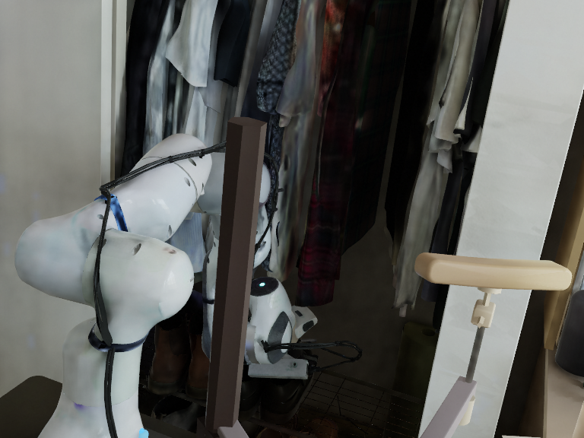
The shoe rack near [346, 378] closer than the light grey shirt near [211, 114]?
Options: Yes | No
No
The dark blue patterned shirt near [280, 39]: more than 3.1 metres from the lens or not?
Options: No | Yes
No
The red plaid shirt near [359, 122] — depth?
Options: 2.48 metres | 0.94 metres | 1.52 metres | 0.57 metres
1.52 metres
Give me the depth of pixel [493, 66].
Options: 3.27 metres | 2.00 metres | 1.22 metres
1.22 metres
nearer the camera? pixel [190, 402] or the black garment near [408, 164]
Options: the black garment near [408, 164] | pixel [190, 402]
the black garment near [408, 164]
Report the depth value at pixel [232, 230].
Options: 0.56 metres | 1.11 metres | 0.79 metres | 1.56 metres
0.56 metres
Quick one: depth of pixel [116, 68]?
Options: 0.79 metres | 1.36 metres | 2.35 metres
1.36 metres
